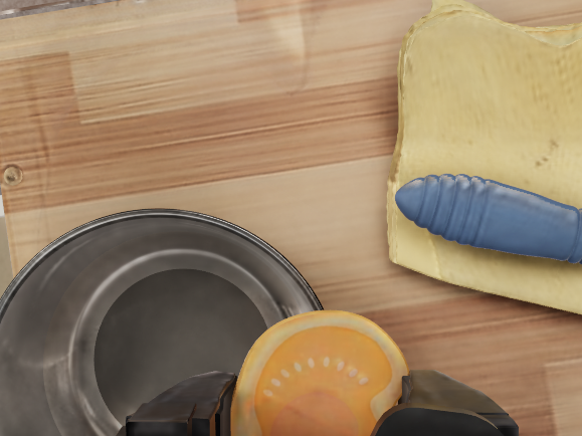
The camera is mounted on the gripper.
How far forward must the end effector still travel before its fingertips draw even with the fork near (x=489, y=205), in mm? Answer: 57 millimeters
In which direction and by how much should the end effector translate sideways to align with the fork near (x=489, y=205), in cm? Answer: Right by 6.4 centimeters
